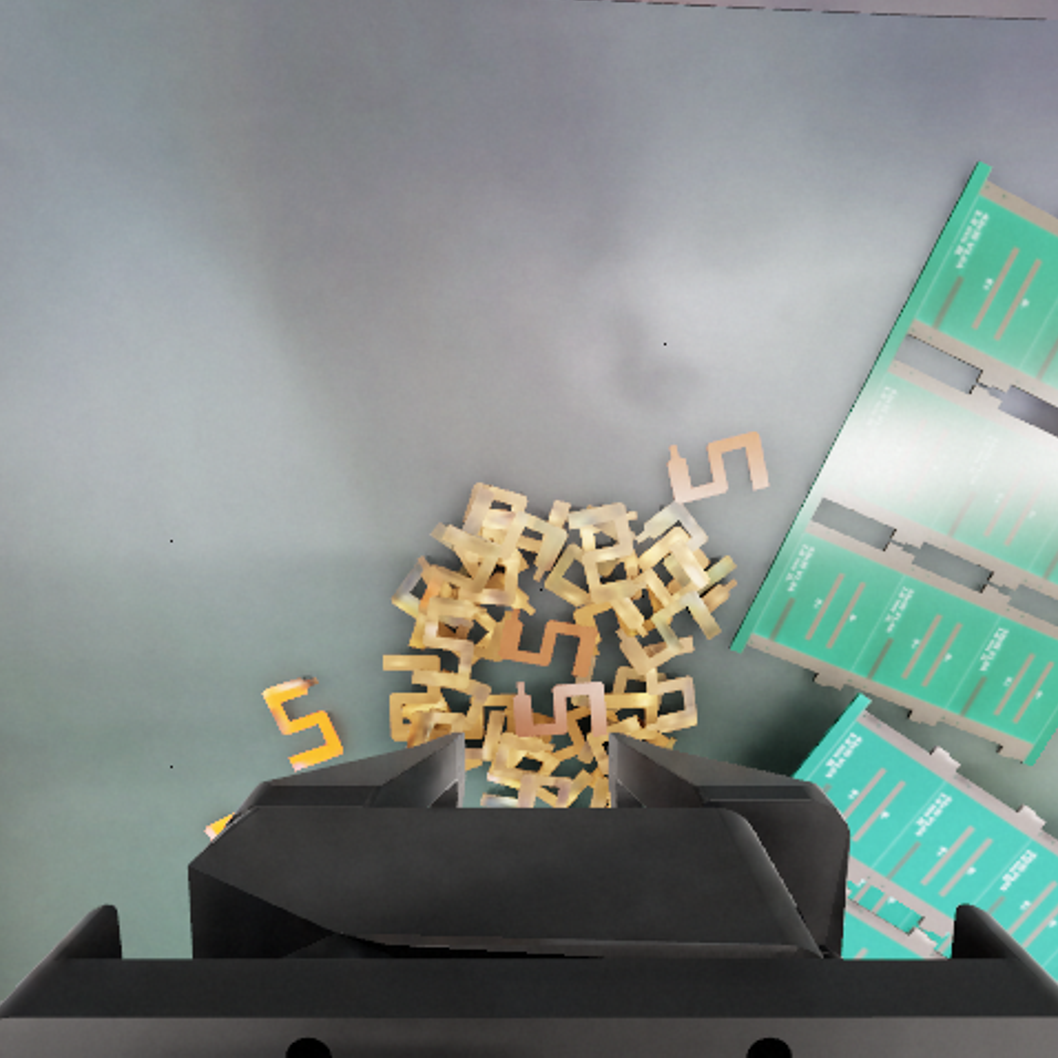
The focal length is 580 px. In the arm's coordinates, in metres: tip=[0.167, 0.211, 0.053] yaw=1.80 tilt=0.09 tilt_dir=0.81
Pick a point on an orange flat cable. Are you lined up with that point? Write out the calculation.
Orange flat cable: pixel (523, 704)
Where the gripper would land: (531, 703)
Error right in the picture: about -0.002 m
Error up in the picture: about 0.003 m
Picture right, in the arm's axes = (cos(yaw), sin(yaw)) = (cos(1.80), sin(1.80)) = (-0.227, 0.974)
Picture up, in the arm's axes = (-sin(yaw), cos(yaw)) = (-0.974, -0.227)
Move = error right * picture right + error up * picture up = -0.002 * (-0.227, 0.974) + 0.003 * (-0.974, -0.227) = (-0.002, -0.003) m
Target = tip + move = (0.167, 0.211) + (-0.002, -0.003) = (0.165, 0.208) m
Length of the move = sqrt((-0.002)^2 + (-0.003)^2) = 0.004 m
Lined up (within 0.02 m)? 0.004 < 0.02, so yes
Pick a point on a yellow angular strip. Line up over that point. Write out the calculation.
Yellow angular strip: pixel (461, 676)
Where the gripper would land: (531, 703)
Error right in the picture: about -0.021 m
Error up in the picture: about 0.013 m
Picture right, in the arm's axes = (cos(yaw), sin(yaw)) = (cos(1.80), sin(1.80)) = (-0.227, 0.974)
Picture up, in the arm's axes = (-sin(yaw), cos(yaw)) = (-0.974, -0.227)
Move = error right * picture right + error up * picture up = -0.021 * (-0.227, 0.974) + 0.013 * (-0.974, -0.227) = (-0.008, -0.023) m
Target = tip + move = (0.167, 0.211) + (-0.008, -0.023) = (0.159, 0.188) m
Length of the move = sqrt((-0.008)^2 + (-0.023)^2) = 0.024 m
Lined up already (within 0.02 m)? 0.024 >= 0.02, so no
